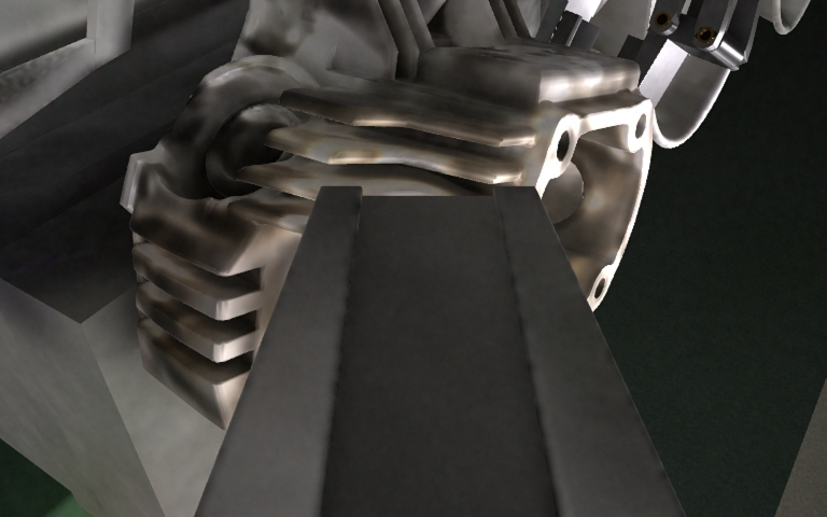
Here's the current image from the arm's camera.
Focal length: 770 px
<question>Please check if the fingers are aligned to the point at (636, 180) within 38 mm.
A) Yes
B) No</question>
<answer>B) No</answer>
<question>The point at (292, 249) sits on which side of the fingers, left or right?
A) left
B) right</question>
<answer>A) left</answer>
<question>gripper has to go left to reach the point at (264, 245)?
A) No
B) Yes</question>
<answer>B) Yes</answer>
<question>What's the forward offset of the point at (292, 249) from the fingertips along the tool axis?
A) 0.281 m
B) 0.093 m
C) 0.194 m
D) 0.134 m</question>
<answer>B) 0.093 m</answer>
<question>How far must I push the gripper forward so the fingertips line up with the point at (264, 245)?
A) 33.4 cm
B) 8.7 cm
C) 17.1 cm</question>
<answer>B) 8.7 cm</answer>
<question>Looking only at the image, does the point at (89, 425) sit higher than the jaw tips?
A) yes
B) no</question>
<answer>B) no</answer>
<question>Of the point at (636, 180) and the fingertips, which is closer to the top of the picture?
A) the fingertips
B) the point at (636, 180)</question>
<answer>B) the point at (636, 180)</answer>
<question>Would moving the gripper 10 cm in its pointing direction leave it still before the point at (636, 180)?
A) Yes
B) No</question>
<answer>A) Yes</answer>
